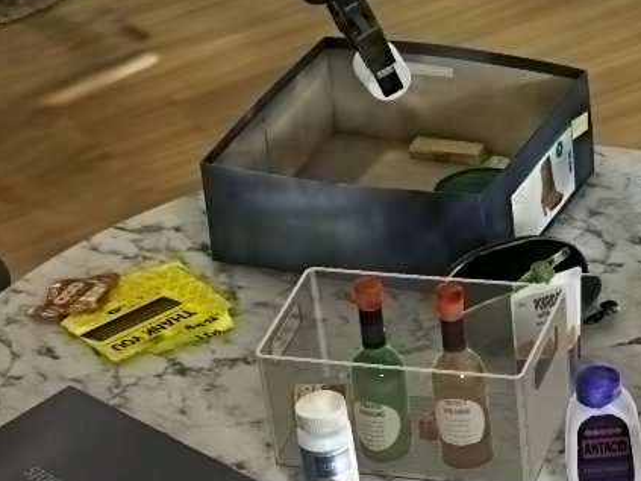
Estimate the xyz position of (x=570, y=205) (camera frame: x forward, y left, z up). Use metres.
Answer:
(3.474, -0.255, 0.036)

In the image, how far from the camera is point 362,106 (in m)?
3.62

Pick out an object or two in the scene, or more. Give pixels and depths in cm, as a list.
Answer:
- small reddish-brown packet (62,298): 341.6 cm
- white capped bottle (332,460): 304.1 cm
- yellow flat package (162,313): 337.8 cm

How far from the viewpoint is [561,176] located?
344.2cm

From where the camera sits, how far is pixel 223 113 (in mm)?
5214

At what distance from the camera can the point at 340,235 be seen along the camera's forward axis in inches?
132.38

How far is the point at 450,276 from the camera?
10.699 feet

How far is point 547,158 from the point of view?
3402mm

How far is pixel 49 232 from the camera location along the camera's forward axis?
16.311 ft

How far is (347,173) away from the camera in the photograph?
357.3 cm
